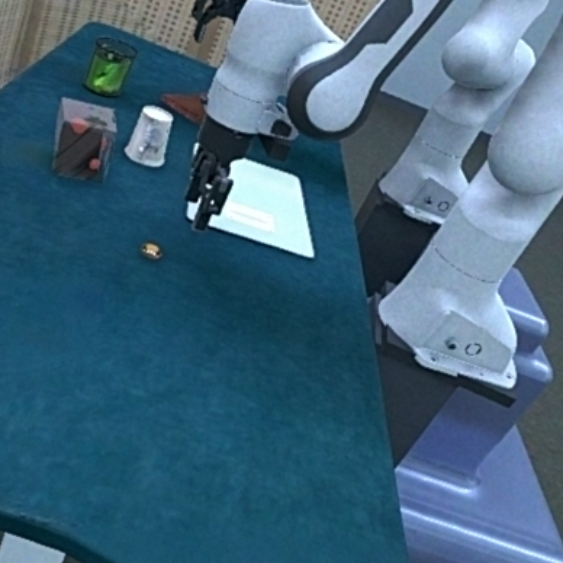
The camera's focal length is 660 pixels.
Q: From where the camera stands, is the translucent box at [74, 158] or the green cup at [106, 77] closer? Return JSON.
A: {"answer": "translucent box"}
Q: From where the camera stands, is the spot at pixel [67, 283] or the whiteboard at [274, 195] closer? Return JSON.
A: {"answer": "spot at pixel [67, 283]"}
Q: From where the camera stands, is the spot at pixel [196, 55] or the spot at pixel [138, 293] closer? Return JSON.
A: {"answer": "spot at pixel [138, 293]"}
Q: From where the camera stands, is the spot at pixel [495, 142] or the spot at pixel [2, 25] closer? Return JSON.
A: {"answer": "spot at pixel [495, 142]"}
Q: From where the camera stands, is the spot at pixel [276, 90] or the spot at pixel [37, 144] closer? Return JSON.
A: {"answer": "spot at pixel [276, 90]"}
